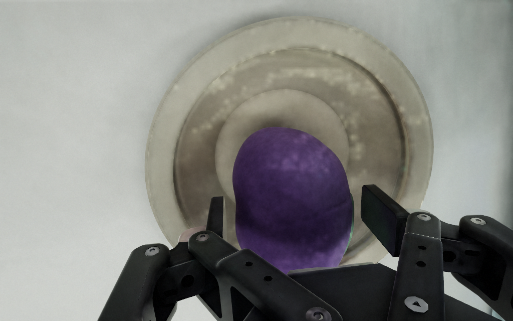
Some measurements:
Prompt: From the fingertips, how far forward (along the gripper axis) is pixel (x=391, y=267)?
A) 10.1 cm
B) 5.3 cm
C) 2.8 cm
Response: C)

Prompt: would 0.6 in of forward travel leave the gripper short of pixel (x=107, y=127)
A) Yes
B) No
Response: A)

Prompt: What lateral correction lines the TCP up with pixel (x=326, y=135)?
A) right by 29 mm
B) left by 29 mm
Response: A)

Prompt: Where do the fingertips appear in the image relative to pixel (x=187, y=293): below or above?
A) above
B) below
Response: A)

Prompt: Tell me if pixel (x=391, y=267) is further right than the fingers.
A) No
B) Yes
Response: B)

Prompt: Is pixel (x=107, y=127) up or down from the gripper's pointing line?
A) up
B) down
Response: A)

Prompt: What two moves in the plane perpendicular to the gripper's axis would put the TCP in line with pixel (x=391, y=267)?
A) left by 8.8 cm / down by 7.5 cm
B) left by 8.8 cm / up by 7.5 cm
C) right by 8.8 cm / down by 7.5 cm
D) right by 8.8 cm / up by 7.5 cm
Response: C)

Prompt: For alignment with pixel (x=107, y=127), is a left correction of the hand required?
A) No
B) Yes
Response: B)

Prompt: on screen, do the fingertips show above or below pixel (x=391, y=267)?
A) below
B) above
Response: B)

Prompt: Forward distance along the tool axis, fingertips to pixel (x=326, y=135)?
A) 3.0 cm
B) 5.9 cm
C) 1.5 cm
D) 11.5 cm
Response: A)

